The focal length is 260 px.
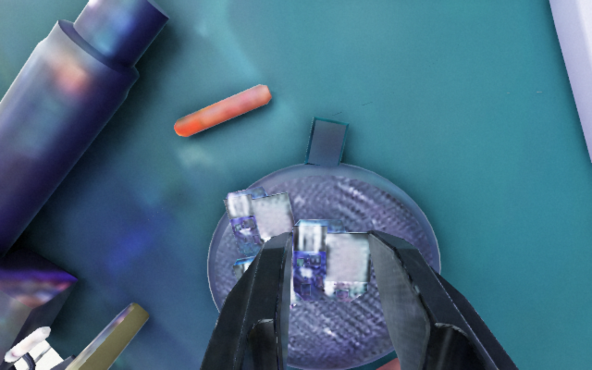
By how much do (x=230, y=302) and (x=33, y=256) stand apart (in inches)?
5.90

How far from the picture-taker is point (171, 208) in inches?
5.48

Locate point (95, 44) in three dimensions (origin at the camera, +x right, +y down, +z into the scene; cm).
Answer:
(-7.4, -5.2, 9.6)

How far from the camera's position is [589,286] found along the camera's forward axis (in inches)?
5.56

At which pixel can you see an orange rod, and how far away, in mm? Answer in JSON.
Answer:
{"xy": [199, 122], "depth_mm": 118}

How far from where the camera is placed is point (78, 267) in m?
0.150

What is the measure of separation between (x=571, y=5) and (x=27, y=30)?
0.233 m

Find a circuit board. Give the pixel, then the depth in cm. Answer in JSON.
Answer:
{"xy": [337, 253], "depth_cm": 10.3}

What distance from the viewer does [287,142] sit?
0.421ft

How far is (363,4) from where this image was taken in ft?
0.369

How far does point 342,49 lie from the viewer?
0.117m

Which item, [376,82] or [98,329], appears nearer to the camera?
[376,82]

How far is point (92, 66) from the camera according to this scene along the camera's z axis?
96 mm

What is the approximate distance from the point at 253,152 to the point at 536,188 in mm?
142

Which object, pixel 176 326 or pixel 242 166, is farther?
pixel 176 326

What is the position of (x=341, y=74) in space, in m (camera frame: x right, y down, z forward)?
(0.021, -0.051, 0.120)

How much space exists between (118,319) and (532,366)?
0.788 feet

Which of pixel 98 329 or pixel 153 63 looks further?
pixel 98 329

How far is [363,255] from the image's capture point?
10.3 cm
